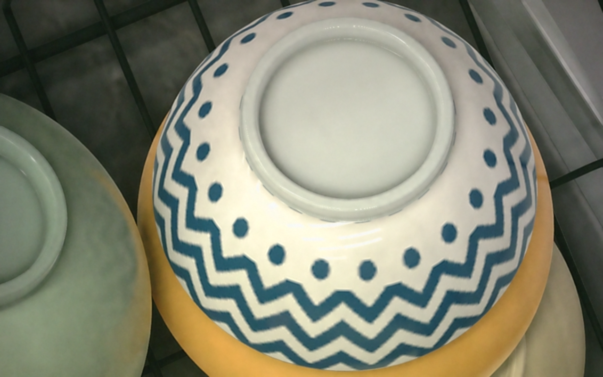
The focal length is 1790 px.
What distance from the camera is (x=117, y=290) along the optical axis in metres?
0.46

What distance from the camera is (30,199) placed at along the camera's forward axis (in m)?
0.45

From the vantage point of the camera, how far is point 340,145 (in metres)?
0.45

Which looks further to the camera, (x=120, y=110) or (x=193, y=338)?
(x=120, y=110)

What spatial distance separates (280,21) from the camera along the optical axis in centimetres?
47.0

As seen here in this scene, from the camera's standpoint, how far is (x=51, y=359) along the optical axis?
44.5 centimetres

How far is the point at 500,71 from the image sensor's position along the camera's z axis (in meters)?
0.57

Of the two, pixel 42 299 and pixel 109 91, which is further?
pixel 109 91

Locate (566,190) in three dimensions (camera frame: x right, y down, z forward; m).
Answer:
(0.085, 0.001, 0.577)

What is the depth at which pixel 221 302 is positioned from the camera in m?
0.47

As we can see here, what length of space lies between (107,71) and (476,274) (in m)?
0.15

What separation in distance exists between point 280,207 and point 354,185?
0.063ft

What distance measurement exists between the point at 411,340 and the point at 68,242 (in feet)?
0.31

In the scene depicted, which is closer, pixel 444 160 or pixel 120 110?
pixel 444 160

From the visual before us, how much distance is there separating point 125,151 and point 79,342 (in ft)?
0.36

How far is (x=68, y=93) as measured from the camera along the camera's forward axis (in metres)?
0.55

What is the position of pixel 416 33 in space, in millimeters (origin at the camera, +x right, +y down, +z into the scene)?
(30, -40, 464)

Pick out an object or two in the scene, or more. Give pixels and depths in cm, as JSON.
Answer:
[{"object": "black wire basket", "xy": [141, 9], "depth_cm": 53.0}]
